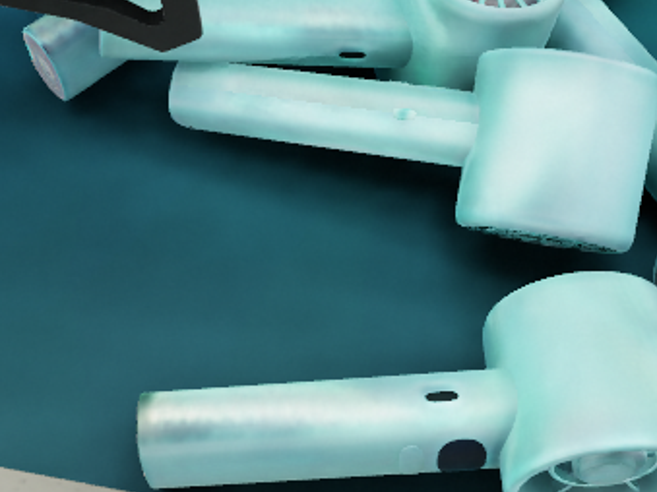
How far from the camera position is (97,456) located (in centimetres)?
36.0

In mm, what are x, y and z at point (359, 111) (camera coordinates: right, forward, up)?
(9, 383, 42)

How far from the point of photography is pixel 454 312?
392mm

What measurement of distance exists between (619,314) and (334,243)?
0.342ft

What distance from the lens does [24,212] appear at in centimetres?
40.5

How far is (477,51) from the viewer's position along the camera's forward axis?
0.395 m

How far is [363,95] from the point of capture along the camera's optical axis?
384 millimetres

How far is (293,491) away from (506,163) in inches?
4.42

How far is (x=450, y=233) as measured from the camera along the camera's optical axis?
408 mm

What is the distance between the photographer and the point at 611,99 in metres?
0.358

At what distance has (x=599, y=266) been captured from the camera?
404 millimetres

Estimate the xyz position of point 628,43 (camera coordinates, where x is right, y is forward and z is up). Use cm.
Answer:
(9.7, 41.1, 6.6)
